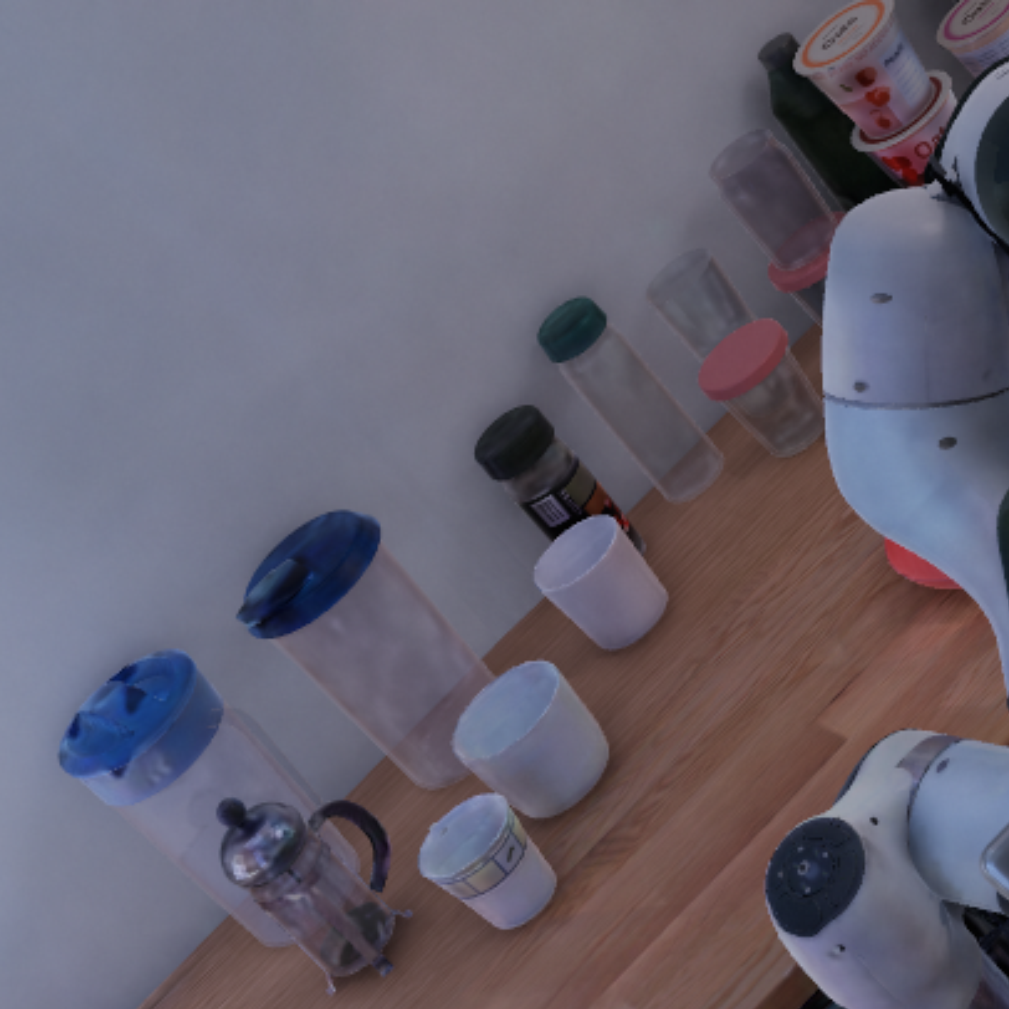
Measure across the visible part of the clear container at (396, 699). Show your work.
Actual size ≈ 11.2 cm
Edges: (352, 721), (456, 629)
Apparent size = √((456 - 352)² + (721 - 629)²) = 139 px
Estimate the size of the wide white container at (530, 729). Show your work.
Actual size ≈ 9.7 cm
Edges: (489, 786), (579, 697)
Apparent size = √((579 - 489)² + (786 - 697)²) = 127 px
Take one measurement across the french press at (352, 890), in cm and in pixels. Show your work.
Actual size ≈ 10.1 cm
Edges: (293, 940), (389, 860)
Apparent size = √((389 - 293)² + (940 - 860)²) = 125 px
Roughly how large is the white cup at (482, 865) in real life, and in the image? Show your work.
Actual size ≈ 10.4 cm
Edges: (448, 813), (522, 924)
Apparent size = √((522 - 448)² + (924 - 813)²) = 133 px
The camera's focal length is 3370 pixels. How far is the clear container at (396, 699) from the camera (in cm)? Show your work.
Depth = focal length × actual size / apparent size = 3370 × 11.2 / 139 = 271.5 cm
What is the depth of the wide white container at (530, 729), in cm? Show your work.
Depth = focal length × actual size / apparent size = 3370 × 9.7 / 127 = 257.4 cm
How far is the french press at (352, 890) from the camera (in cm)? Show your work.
Depth = focal length × actual size / apparent size = 3370 × 10.1 / 125 = 272.3 cm
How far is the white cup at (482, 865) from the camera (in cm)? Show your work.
Depth = focal length × actual size / apparent size = 3370 × 10.4 / 133 = 263.5 cm
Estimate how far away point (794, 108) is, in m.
2.765
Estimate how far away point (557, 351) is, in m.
2.741
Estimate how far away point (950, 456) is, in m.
1.873
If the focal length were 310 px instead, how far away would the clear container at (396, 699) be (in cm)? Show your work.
Depth = focal length × actual size / apparent size = 310 × 11.2 / 139 = 25.0 cm
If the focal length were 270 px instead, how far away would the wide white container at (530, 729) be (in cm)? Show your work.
Depth = focal length × actual size / apparent size = 270 × 9.7 / 127 = 20.6 cm
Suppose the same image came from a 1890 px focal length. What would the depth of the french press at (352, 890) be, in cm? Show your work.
Depth = focal length × actual size / apparent size = 1890 × 10.1 / 125 = 152.7 cm
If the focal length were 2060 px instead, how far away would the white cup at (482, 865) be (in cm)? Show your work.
Depth = focal length × actual size / apparent size = 2060 × 10.4 / 133 = 161.1 cm
